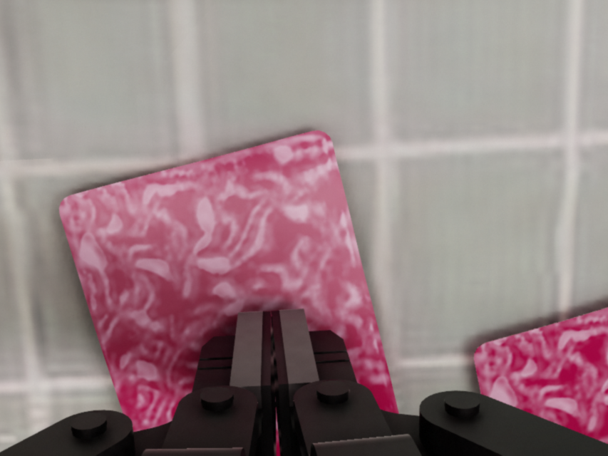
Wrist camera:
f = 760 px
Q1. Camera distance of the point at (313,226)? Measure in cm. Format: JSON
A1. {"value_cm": 15.6}

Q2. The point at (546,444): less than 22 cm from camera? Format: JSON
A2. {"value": true}

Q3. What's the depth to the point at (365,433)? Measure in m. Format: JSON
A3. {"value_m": 0.105}

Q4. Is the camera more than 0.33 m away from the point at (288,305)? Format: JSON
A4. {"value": false}

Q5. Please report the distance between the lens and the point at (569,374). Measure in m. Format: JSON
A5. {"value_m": 0.166}

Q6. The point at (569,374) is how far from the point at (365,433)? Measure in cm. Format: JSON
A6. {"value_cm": 7.9}

